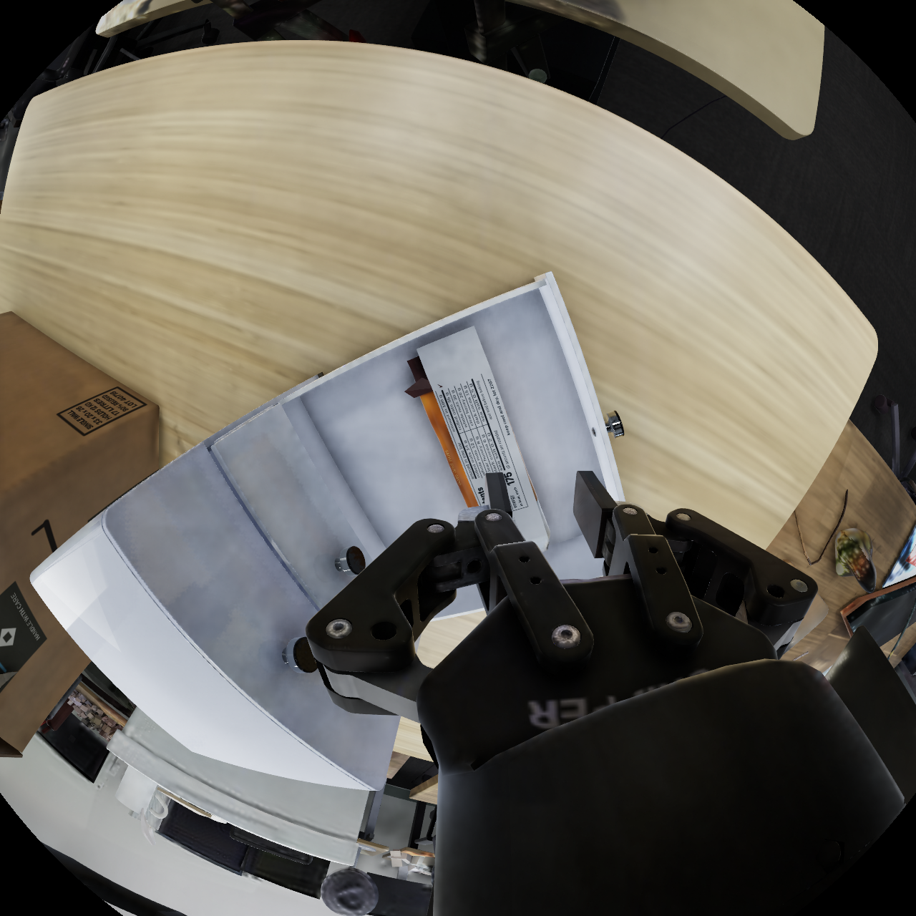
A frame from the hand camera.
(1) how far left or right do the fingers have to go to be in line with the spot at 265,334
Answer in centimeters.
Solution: Left: 15.6 centimetres.
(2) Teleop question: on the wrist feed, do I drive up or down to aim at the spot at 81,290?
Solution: Up.
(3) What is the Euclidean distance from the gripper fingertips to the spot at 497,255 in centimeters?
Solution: ~12.2 centimetres.
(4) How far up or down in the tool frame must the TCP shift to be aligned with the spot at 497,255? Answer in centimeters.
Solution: Up: 10.7 centimetres.
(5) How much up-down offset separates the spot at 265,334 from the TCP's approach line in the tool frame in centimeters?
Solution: Up: 6.9 centimetres.
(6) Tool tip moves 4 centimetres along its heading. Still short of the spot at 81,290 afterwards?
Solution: Yes.
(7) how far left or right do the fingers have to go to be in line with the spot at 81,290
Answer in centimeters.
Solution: Left: 37.0 centimetres.
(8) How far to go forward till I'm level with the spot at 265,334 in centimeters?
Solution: ~7.3 centimetres.
